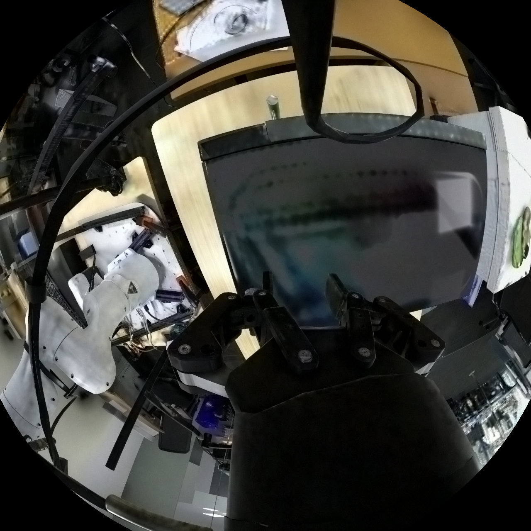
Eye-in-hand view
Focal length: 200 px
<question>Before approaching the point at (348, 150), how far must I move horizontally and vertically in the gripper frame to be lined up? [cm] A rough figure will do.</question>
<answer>6 to the right, 12 up</answer>
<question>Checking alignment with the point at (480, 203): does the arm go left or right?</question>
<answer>right</answer>
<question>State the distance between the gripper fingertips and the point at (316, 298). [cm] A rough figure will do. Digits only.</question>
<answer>12</answer>
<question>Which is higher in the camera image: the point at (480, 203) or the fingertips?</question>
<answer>the point at (480, 203)</answer>
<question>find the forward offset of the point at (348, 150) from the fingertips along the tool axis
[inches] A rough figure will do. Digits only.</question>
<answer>3</answer>
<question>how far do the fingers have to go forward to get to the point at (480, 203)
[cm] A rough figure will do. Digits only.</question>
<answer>6</answer>
